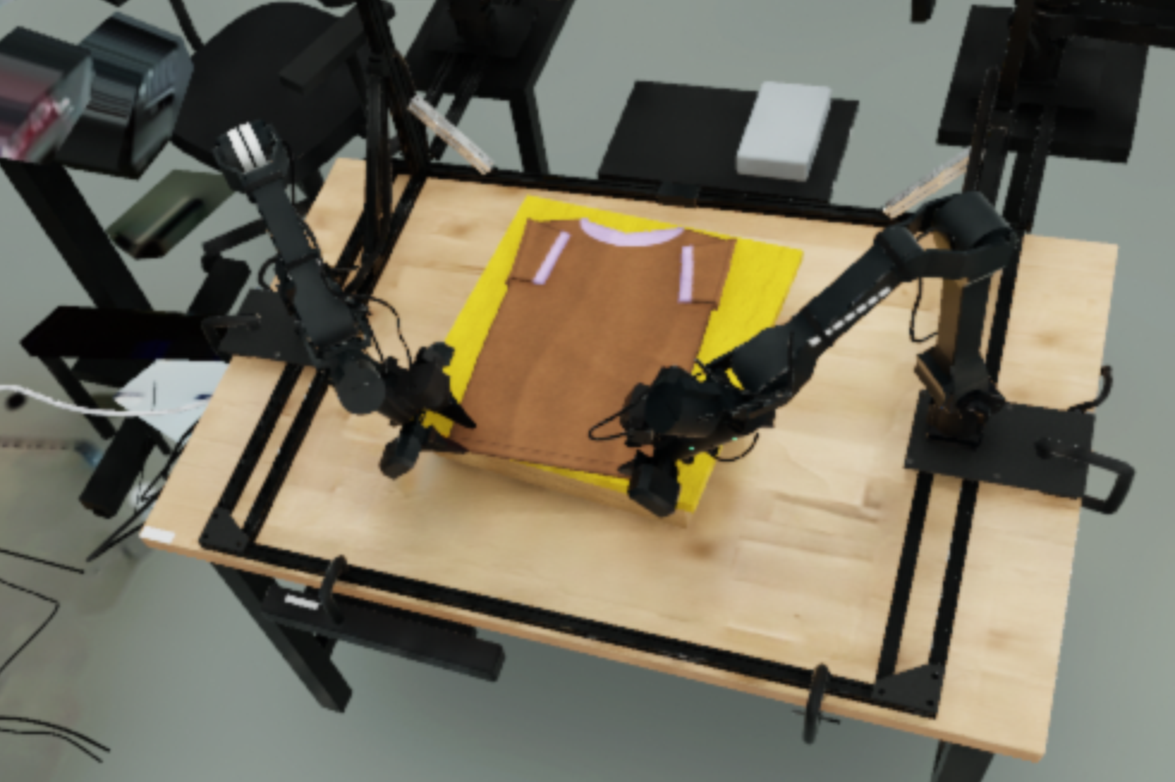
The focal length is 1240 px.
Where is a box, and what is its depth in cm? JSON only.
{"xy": [790, 144], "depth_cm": 189.9}
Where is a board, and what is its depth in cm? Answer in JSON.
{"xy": [467, 321], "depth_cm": 174.8}
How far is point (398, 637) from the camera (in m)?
1.673
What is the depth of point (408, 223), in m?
2.017
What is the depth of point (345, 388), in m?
1.451
